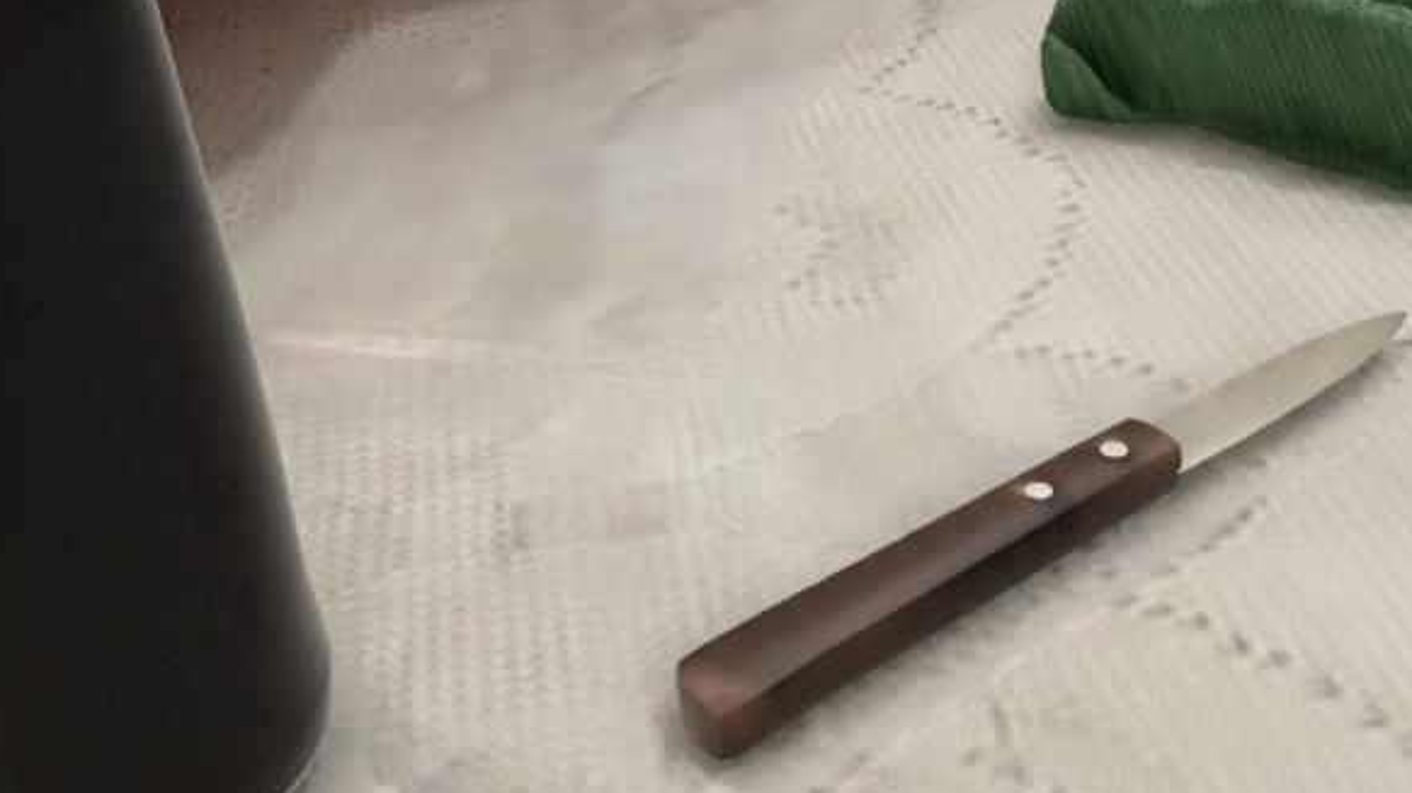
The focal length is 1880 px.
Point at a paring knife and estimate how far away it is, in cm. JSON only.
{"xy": [799, 675], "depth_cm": 28.5}
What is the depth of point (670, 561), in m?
0.33
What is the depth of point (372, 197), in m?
0.45
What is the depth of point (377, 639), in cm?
31.3
